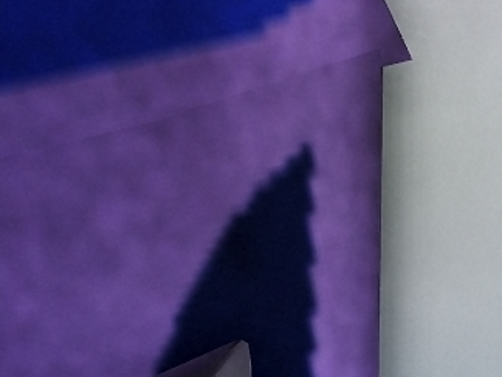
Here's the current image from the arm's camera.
- In this picture, how far from the camera is the point at (96, 86)?
- It's about 9.7 centimetres away.
- Before grasping the point at (96, 86), what lateral and vertical alignment move is needed?
- Move 3.0 centimetres to the left and 2.6 centimetres up.
